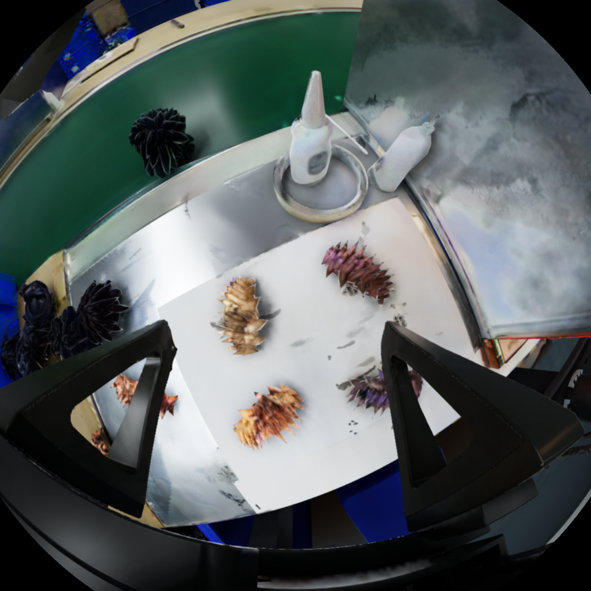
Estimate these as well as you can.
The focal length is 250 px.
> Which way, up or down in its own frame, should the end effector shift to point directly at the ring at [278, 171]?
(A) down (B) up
B
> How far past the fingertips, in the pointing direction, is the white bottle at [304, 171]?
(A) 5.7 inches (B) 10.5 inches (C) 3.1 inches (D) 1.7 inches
A
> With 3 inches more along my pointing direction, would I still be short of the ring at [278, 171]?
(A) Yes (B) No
A
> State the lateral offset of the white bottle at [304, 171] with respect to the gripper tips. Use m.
0.016 metres right
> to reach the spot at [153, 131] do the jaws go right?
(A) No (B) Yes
A
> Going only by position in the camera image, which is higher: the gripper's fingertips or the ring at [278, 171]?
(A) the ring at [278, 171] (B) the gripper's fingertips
A
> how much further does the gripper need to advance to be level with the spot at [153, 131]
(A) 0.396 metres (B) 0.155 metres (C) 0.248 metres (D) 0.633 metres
B
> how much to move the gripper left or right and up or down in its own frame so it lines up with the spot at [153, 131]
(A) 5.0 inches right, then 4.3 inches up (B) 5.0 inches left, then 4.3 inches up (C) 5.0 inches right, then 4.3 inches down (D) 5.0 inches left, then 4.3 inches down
B
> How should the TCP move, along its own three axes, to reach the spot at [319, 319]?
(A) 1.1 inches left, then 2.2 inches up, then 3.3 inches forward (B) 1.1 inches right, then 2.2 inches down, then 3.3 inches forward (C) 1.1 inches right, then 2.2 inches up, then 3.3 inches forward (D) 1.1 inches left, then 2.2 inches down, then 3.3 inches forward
B
